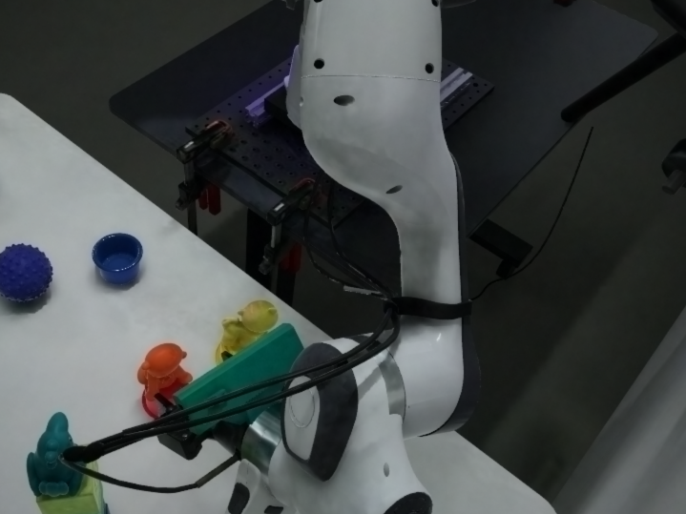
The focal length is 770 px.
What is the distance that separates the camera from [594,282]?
2077 mm

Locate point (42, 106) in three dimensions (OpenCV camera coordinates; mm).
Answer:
(-904, -454, 2253)

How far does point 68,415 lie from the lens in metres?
1.01

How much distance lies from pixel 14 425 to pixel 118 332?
190 millimetres

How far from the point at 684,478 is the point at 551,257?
5.189ft

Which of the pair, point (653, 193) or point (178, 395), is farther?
point (653, 193)

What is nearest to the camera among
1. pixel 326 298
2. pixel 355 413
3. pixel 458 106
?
pixel 355 413

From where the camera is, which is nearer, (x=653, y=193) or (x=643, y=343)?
(x=643, y=343)

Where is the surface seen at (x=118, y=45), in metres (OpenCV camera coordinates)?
(-0.736, -0.696, 2.475)

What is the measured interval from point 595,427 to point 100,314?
1.20 meters

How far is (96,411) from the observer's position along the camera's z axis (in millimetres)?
1016

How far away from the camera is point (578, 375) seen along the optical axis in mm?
1888

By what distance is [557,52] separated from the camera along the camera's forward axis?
147.3 centimetres

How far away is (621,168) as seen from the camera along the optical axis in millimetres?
2374

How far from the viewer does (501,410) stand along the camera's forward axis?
1.80 meters

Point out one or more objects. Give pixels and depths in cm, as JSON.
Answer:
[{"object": "dark blue spiky ball", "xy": [23, 263], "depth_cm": 105.4}, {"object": "teal animal toy", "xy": [55, 433], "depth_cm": 70.4}, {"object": "yellow toy", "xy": [252, 330], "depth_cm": 101.5}, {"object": "dark blue cup", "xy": [120, 269], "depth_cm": 111.1}, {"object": "orange toy", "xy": [155, 365], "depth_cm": 94.1}]

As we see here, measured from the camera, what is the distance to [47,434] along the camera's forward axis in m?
0.70

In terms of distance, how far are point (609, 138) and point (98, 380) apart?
6.251ft
